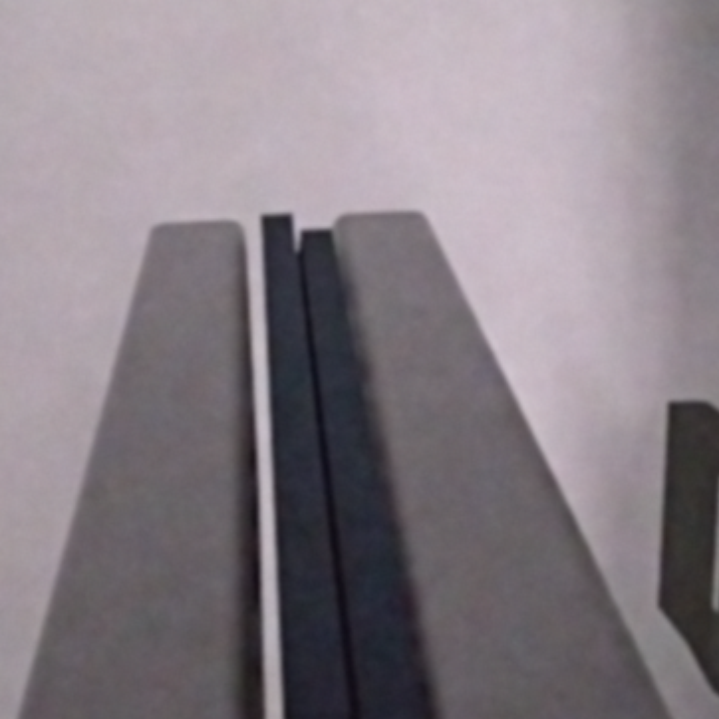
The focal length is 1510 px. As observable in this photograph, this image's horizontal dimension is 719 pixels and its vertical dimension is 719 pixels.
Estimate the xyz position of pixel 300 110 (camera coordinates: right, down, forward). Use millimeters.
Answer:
(-7, -29, 174)

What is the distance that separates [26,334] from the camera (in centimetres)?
17.7

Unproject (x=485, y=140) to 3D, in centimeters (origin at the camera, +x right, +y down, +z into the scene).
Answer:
(1.5, -2.6, 17.7)

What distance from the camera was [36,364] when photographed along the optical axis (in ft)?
0.58

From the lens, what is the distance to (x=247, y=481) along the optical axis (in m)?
0.06

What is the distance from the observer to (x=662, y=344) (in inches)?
7.25

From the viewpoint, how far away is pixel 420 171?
0.18 metres

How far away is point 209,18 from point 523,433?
0.387ft

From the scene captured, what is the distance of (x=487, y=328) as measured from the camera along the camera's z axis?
18.2 centimetres

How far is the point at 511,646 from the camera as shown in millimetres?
49

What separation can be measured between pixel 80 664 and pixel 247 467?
0.02 meters

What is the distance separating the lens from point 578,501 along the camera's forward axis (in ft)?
0.62

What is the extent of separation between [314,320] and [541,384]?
10.9cm

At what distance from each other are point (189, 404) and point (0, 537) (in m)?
0.12

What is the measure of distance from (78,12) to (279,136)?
0.03 metres

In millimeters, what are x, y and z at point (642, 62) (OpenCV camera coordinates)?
(33, -34, 176)

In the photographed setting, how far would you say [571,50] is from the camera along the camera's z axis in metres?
0.17
